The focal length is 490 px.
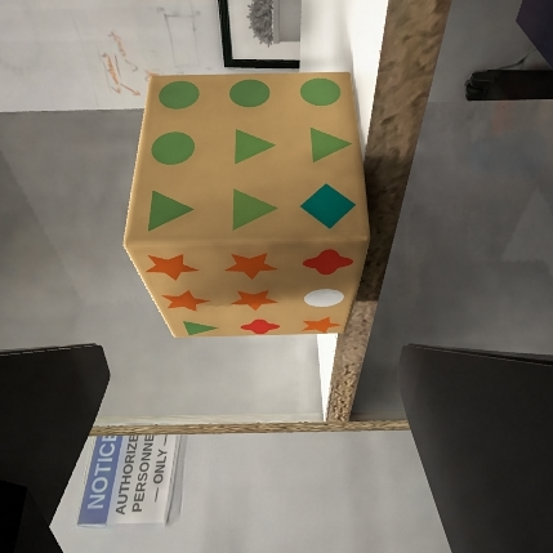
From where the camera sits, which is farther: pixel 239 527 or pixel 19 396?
pixel 239 527

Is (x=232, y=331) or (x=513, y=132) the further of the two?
(x=513, y=132)

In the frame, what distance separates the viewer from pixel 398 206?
5.33 inches

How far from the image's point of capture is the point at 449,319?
287 millimetres

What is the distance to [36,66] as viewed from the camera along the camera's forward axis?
1231 millimetres

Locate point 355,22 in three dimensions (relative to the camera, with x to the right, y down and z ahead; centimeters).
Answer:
(2.1, -6.9, 13.3)

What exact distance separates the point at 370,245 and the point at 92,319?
0.20m

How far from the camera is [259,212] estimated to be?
0.374 feet

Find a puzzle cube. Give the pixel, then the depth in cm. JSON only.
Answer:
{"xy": [221, 178], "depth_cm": 11.9}

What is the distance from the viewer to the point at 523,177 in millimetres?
368

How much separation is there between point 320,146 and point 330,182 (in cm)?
1.2

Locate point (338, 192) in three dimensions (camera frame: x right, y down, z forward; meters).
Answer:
(0.015, -0.020, 0.116)

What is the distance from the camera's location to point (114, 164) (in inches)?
15.17

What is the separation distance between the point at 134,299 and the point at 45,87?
3.983 feet

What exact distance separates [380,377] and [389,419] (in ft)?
0.08

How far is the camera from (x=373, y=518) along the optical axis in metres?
1.15

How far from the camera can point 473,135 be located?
403 mm

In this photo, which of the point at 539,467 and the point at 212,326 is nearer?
the point at 539,467
